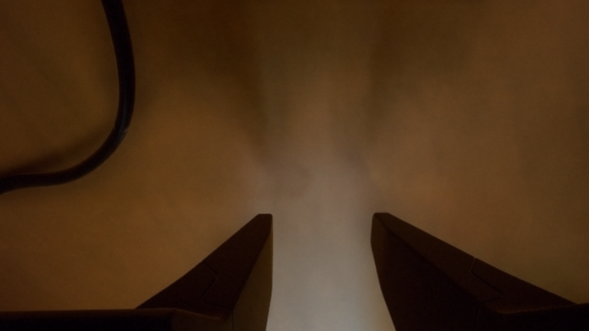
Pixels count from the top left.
Input: Not the pixel distance, the real one: how far is point (x=251, y=245) from the black cable at (x=11, y=184)? No need to be exact.
Output: 3 inches
Input: distance from camera to the black cable at (x=11, y=184)?
1: 2 inches 2: 3 inches 3: 5 inches
Output: 3
Input: Depth reading at point (x=251, y=245)?
1: 2 inches 2: 3 inches 3: 1 inch
Output: 2
Input: how far away is point (x=11, y=181) from the camera in this shot
1: 3 inches 2: 5 inches
Output: 2
